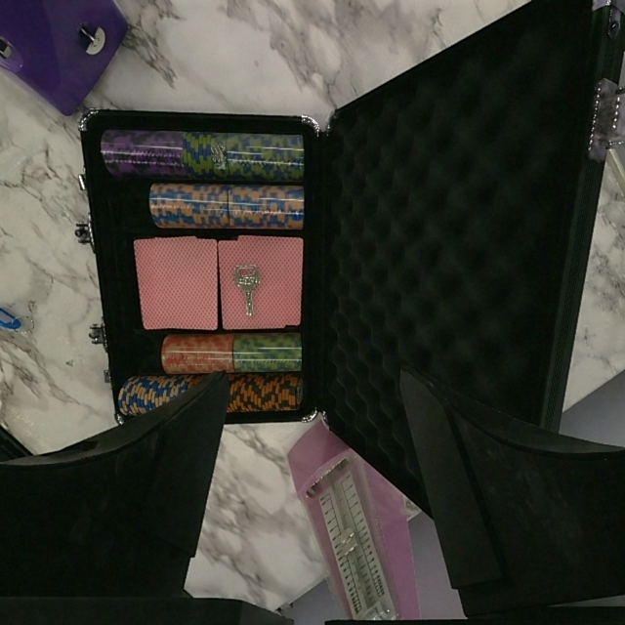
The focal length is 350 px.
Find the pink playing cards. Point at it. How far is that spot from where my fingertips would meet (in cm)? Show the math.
Where the fingertips would meet: at (314, 363), depth ≈ 14.3 cm
Pink playing cards: at (197, 306), depth ≈ 34.0 cm
Forward = object depth - fingertip depth = 34.0 - 14.3 = 19.7 cm
Right of the fingertips ≈ -11.4 cm
Down from the fingertips ≈ -2.7 cm
Straight-line distance = √(forward² + right² + down²) = √(19.7² + (-11.4)² + (-2.7)²) = 22.9 cm
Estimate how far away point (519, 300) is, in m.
0.176
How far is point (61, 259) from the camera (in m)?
0.350
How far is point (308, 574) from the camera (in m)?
0.457
